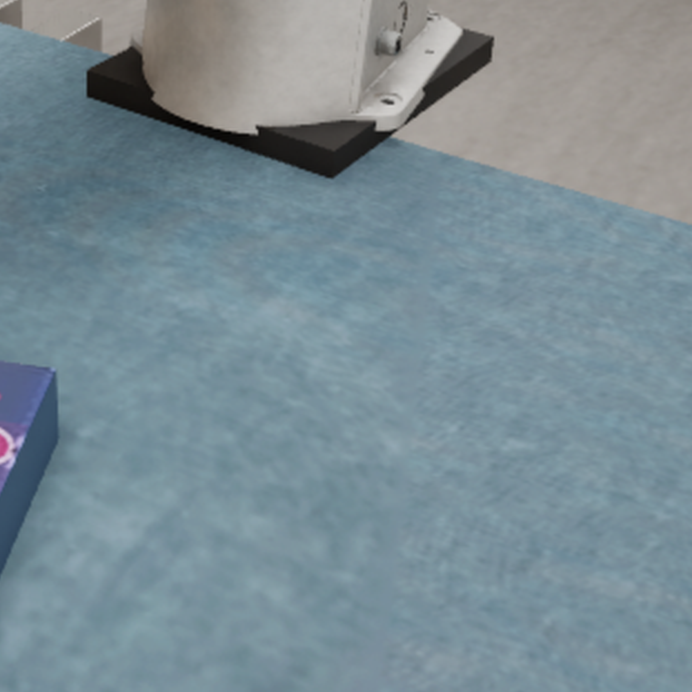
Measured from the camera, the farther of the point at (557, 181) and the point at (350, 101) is the point at (557, 181).
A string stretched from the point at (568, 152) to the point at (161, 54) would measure one hundred seventy-six centimetres.
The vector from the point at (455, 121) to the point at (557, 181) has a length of twenty-four centimetres.
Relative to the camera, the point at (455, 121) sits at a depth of two hundred seventy-two centimetres.
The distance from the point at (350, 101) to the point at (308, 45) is four centimetres.
